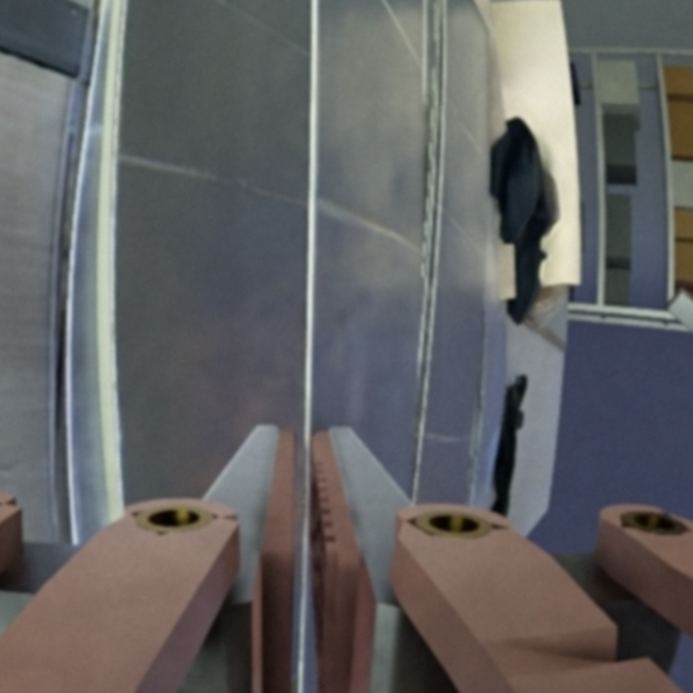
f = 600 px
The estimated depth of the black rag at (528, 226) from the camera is 20.1 inches.
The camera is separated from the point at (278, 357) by 8.3 inches.
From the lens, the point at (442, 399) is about 12.3 inches away.
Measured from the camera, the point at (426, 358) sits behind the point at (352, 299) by 6.7 inches.
